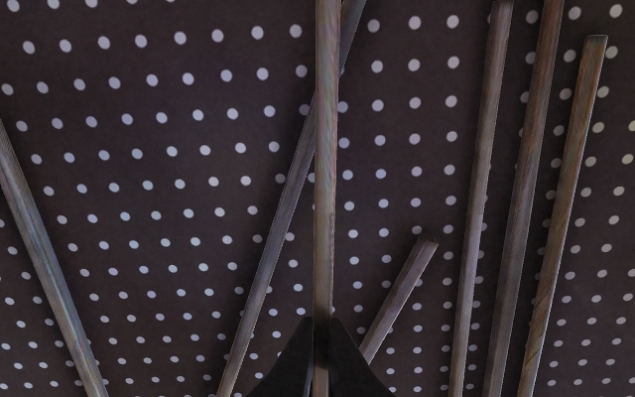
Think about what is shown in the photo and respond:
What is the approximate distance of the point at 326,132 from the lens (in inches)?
3.36

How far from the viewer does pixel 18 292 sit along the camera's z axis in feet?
0.53

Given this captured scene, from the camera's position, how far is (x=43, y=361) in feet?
0.58

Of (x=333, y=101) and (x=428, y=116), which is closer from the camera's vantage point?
(x=333, y=101)

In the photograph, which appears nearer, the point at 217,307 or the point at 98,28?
the point at 98,28

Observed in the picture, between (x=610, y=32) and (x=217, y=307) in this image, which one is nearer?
(x=610, y=32)

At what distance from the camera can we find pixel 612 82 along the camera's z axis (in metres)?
0.12

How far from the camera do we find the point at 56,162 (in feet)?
0.45

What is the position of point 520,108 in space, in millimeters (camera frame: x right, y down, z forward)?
(67, -30, 129)

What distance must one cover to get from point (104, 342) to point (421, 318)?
0.14 metres

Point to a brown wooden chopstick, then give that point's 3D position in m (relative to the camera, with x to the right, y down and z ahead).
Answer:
[323,23], at (0.001, -0.034, 0.077)

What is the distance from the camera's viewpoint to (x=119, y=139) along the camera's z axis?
13.5 cm

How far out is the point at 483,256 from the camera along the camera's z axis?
15.2 centimetres

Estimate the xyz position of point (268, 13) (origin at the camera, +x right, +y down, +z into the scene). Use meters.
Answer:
(-0.015, -0.056, 0.119)

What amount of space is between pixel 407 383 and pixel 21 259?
172 mm

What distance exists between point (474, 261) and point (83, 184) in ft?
0.48

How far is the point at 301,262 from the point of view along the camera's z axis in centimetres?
15.4

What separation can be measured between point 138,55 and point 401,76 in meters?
0.08
